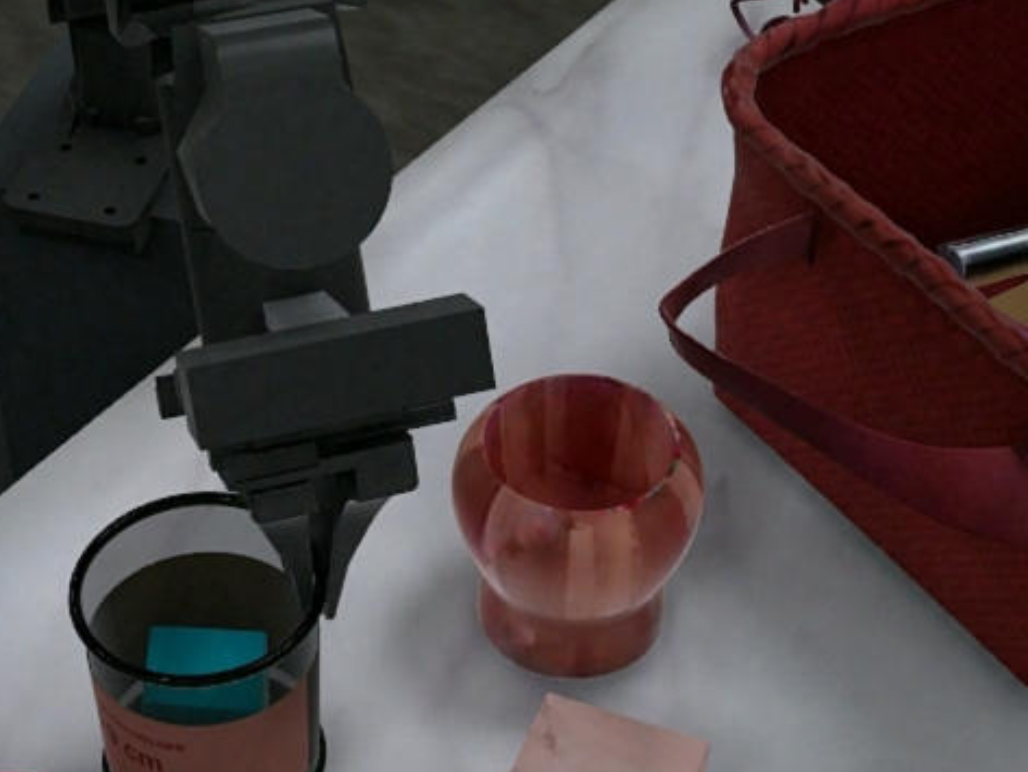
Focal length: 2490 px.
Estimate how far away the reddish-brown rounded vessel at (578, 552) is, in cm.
98.5
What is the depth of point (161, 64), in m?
1.218
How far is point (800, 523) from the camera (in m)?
1.049
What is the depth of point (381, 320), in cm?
73.7
